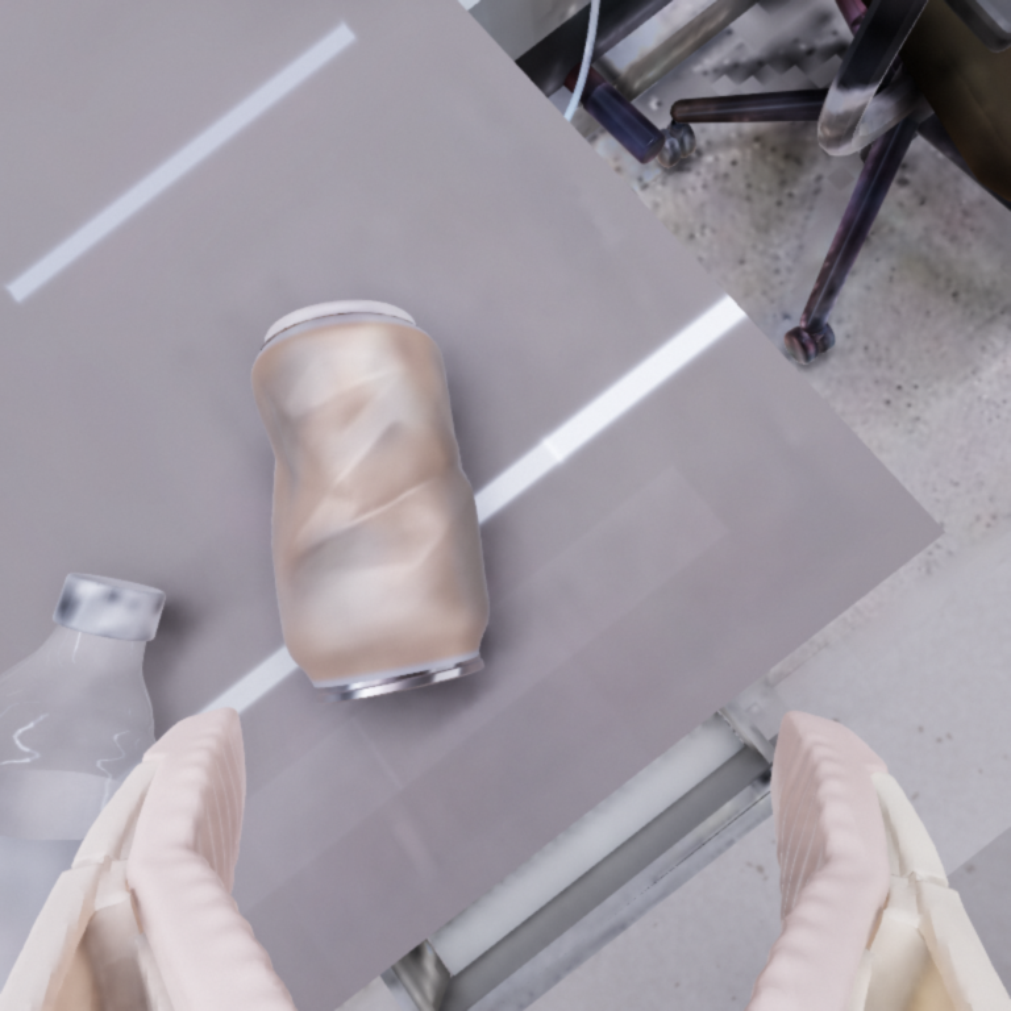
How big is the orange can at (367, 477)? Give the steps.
Actual span ≈ 12.0 cm
Endpoints: (344, 300), (395, 692)
Span in pixels = √((395 - 344)² + (692 - 300)²) = 395 px
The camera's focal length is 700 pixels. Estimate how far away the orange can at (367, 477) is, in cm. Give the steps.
Distance = focal length × actual span / span in pixels = 700 × 12.0 / 395 = 21.3 cm
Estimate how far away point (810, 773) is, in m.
0.122
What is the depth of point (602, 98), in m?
1.110
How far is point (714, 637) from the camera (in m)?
0.251
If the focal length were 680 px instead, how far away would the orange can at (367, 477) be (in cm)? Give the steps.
Distance = focal length × actual span / span in pixels = 680 × 12.0 / 395 = 20.7 cm
